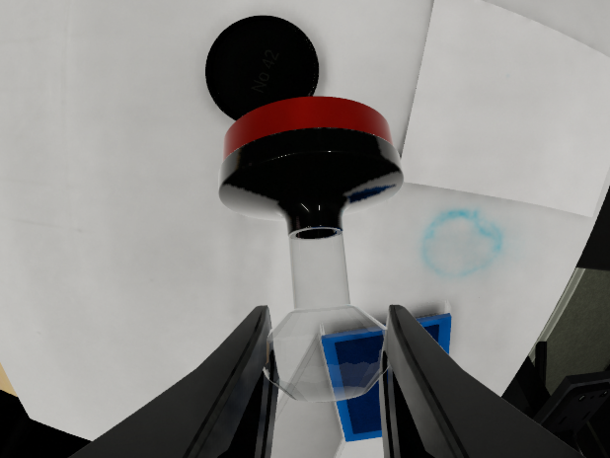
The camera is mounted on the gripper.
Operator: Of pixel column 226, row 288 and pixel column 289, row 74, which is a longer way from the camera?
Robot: pixel column 226, row 288
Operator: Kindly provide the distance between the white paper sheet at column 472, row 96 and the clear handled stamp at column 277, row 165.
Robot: roughly 13.9 cm
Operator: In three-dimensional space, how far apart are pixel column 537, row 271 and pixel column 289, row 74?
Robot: Roughly 20.5 cm.
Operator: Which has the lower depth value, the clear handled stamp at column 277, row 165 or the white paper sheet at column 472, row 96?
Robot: The clear handled stamp is in front.
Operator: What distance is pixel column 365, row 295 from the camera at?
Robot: Its depth is about 22.8 cm.
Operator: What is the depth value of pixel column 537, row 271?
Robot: 22.1 cm.
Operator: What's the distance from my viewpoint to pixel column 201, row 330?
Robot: About 24.2 cm from the camera.
